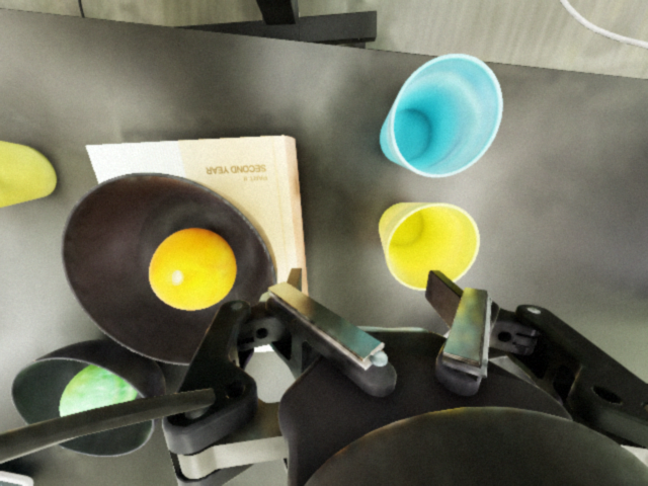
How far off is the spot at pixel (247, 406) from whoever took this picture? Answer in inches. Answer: 2.5
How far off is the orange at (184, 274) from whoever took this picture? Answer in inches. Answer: 7.3
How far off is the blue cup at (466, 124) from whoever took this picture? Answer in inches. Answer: 7.5
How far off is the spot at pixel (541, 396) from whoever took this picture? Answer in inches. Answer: 2.7
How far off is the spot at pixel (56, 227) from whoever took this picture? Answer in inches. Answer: 10.9
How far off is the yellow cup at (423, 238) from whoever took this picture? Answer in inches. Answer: 10.5
